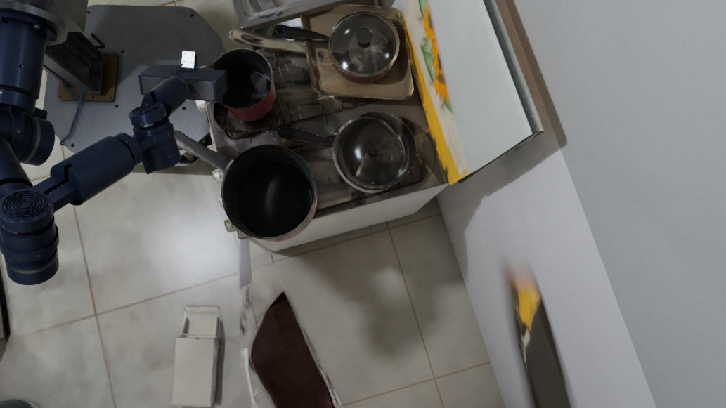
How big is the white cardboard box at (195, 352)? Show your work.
True size ≈ 34.9 cm
Opposite edges: (192, 405), (199, 307)
Size in the image = √((199 − 192)² + (405 − 307)²) = 98 px
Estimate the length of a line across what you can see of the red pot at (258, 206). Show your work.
True size ≈ 17.8 cm
Opposite edges: (236, 227), (248, 148)
Size in the image = √((248 − 236)² + (227 − 148)²) = 80 px
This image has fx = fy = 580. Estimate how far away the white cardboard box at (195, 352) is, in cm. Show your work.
Distance = focal length × true size ÷ size in the image = 580 × 34.9 ÷ 98 = 206.6 cm
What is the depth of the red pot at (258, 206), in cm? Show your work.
Distance = focal length × true size ÷ size in the image = 580 × 17.8 ÷ 80 = 129.1 cm
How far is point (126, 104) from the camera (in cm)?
195.1
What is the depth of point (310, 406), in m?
2.137
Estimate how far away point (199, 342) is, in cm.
211.4
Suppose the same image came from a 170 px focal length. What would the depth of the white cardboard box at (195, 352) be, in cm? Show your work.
Distance = focal length × true size ÷ size in the image = 170 × 34.9 ÷ 98 = 60.5 cm
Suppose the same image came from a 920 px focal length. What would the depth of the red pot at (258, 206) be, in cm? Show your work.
Distance = focal length × true size ÷ size in the image = 920 × 17.8 ÷ 80 = 204.7 cm
